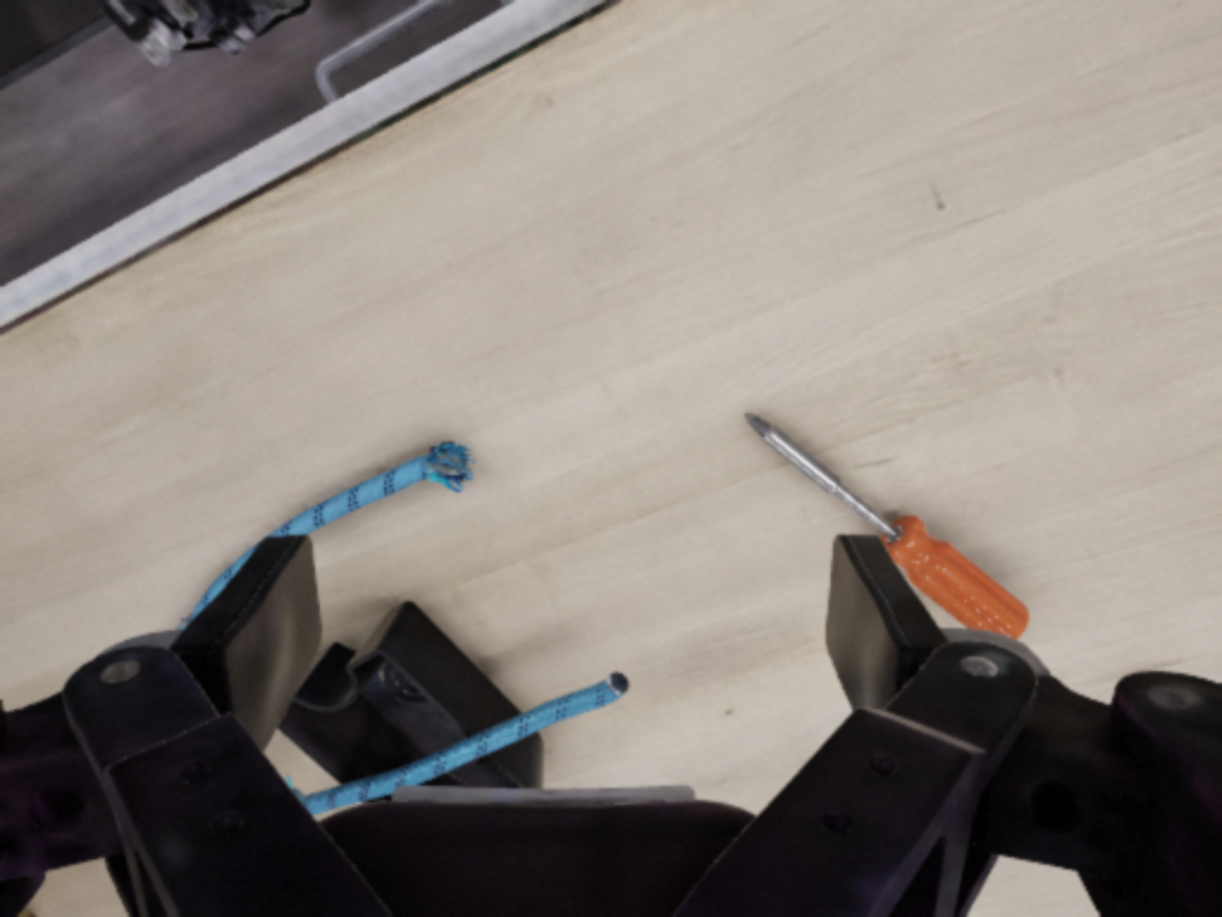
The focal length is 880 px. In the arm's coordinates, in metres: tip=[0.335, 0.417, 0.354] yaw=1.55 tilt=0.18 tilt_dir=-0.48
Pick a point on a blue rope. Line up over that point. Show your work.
Blue rope: at (426, 765)
Where the gripper would land: (645, 201)
Gap right in the image ≈ -0.115 m
Gap up in the image ≈ -0.298 m
Image right, in the arm's axes = (cos(yaw), sin(yaw)) = (cos(1.55), sin(1.55)) = (0.021, 1.000)
Image up, in the arm's axes = (-sin(yaw), cos(yaw)) = (-1.000, 0.021)
Move = gap right × image right + gap up × image up = -0.115 × (0.021, 1.000) + (-0.298) × (-1.000, 0.021) = (0.296, -0.121) m
Target = tip + move = (0.335, 0.417) + (0.296, -0.121) = (0.631, 0.296) m
Length of the move = √(0.296² + (-0.121)²) = 0.320 m
Lined up before moving (within 0.02 m)? 0.320 ≥ 0.02, so no
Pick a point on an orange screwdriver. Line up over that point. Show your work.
Orange screwdriver: at (1003, 614)
Where the gripper would land: (645, 201)
Gap right in the image ≈ 0.193 m
Gap up in the image ≈ -0.203 m
Image right, in the arm's axes = (cos(yaw), sin(yaw)) = (cos(1.55), sin(1.55)) = (0.021, 1.000)
Image up, in the arm's axes = (-sin(yaw), cos(yaw)) = (-1.000, 0.021)
Move = gap right × image right + gap up × image up = 0.193 × (0.021, 1.000) + (-0.203) × (-1.000, 0.021) = (0.207, 0.189) m
Target = tip + move = (0.335, 0.417) + (0.207, 0.189) = (0.542, 0.606) m
Length of the move = √(0.207² + 0.189²) = 0.280 m
Lined up before moving (within 0.02 m)? 0.280 ≥ 0.02, so no
